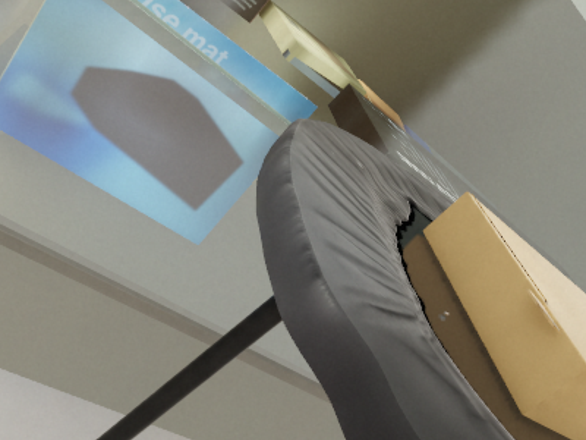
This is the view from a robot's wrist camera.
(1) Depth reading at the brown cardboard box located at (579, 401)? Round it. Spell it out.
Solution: twenty-nine centimetres
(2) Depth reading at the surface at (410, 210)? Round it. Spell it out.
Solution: forty-four centimetres
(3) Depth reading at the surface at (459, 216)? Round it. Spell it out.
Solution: thirty-nine centimetres
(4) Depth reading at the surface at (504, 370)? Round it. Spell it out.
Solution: thirty-one centimetres
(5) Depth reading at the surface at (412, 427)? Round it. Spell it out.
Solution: twenty centimetres
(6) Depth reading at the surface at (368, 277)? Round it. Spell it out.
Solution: twenty-six centimetres
